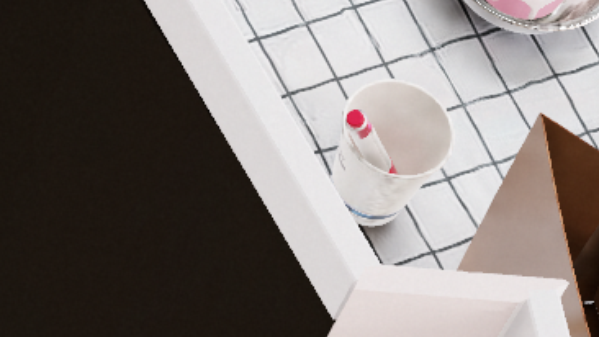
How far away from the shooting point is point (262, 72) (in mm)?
1562

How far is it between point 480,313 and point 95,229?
0.221 meters

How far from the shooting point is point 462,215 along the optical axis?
2841 millimetres

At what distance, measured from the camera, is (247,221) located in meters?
1.590

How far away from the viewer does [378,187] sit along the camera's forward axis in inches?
108.74

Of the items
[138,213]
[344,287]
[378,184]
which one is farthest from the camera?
[378,184]

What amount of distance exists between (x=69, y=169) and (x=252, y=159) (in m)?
0.162

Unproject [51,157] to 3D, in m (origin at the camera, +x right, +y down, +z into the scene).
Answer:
(-0.101, -0.004, 1.718)

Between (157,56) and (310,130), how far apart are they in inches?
48.87

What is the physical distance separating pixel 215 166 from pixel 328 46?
1294 mm

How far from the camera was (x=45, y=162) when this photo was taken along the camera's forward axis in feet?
5.657

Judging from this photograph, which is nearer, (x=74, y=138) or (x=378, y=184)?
(x=74, y=138)

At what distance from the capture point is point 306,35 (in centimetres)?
288.6

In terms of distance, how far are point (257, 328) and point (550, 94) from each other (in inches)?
51.84

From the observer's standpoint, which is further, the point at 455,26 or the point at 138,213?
the point at 455,26

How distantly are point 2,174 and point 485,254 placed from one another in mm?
947

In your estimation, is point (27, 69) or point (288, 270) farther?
point (27, 69)

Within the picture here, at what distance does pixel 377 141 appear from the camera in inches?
107.74

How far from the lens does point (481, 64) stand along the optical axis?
2910mm

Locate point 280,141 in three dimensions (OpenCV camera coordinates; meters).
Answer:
(-0.007, -0.010, 1.548)

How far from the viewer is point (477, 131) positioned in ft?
9.445

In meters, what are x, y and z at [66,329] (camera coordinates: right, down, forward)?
(-0.098, 0.067, 1.765)

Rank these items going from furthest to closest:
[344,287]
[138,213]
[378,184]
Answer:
1. [378,184]
2. [138,213]
3. [344,287]
